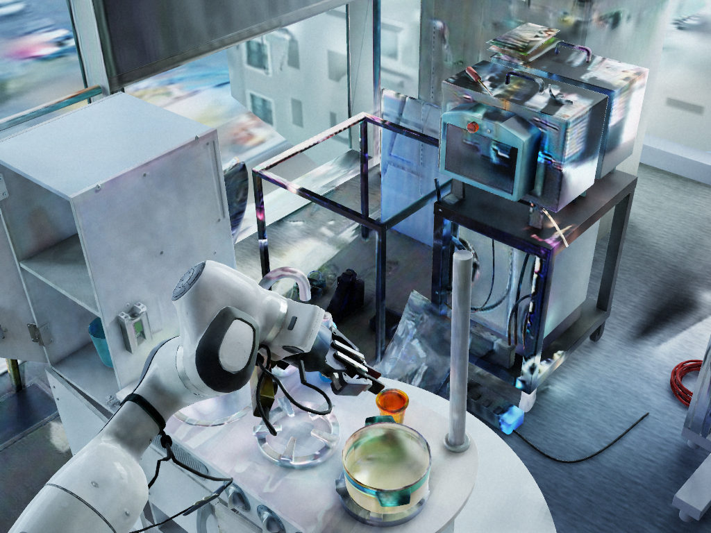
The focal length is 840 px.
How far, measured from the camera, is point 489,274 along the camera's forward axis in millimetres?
2900

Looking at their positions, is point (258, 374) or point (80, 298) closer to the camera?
point (258, 374)

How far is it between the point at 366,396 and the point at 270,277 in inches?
10.07

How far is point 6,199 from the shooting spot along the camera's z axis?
1.397 meters

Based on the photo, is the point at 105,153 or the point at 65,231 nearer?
the point at 105,153

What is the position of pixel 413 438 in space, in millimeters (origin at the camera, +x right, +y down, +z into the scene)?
(84, 249, 1213)

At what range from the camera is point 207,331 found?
1.082 metres

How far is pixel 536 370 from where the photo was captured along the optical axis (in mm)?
2871

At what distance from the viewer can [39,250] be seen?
148.5 centimetres

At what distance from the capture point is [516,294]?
2760 millimetres

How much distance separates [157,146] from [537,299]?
1.654 m

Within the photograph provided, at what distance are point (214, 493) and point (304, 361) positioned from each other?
0.234 m

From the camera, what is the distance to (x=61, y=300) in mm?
1562

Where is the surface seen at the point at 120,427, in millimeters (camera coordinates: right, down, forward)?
(-304, 209, 1082)

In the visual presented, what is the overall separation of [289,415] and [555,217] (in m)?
1.621

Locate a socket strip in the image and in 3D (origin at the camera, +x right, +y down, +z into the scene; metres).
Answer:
[491, 408], at (0.480, 0.502, 2.954)

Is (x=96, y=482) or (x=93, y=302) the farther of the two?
(x=93, y=302)

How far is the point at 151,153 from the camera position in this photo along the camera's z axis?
4.280 ft

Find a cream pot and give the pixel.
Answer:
(382,459)
